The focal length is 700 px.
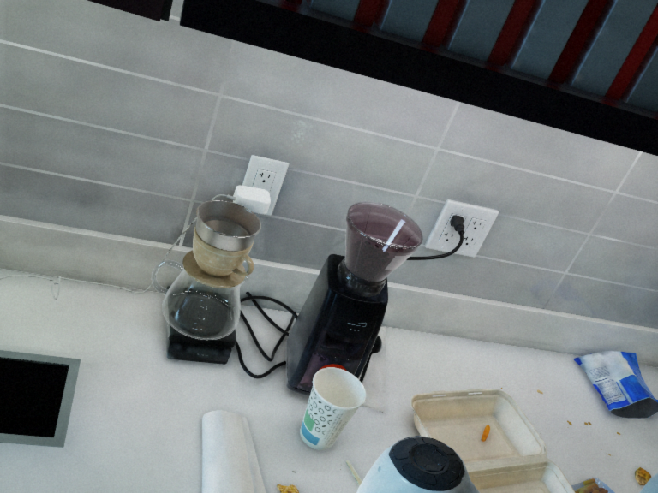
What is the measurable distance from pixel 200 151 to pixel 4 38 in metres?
0.340

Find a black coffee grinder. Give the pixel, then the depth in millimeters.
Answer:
[341, 291], 1149 millimeters

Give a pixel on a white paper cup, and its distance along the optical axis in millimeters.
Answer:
[322, 413], 1088 millimeters

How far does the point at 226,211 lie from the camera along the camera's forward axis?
1.208 meters

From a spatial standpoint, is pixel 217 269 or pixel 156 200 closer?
pixel 217 269

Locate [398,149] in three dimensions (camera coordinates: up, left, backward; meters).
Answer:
(0.176, -0.126, -1.260)

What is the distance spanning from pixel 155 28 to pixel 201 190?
29.3 centimetres

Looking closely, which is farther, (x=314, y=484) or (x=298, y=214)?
(x=298, y=214)

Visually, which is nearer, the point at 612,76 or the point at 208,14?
the point at 208,14

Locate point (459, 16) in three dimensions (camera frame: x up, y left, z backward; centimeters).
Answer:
(27.1, -15.4, -82.2)

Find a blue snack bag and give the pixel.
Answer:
[631, 388]

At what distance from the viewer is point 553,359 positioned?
5.226 ft

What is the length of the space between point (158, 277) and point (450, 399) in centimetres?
59.0

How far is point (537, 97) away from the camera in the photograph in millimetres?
854

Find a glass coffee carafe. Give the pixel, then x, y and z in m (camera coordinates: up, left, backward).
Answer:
(201,319), at (-0.125, 0.217, -1.190)

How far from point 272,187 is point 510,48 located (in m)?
0.537

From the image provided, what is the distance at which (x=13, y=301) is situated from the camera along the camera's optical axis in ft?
3.892

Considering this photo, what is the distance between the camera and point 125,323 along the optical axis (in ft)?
4.046

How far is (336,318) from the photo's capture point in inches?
45.30

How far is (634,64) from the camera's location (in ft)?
2.941

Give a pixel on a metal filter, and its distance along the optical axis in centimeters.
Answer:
(230, 228), 121.2 centimeters

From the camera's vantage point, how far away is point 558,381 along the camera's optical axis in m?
1.529

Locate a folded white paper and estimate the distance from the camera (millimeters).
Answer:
(224, 471), 1018 millimeters
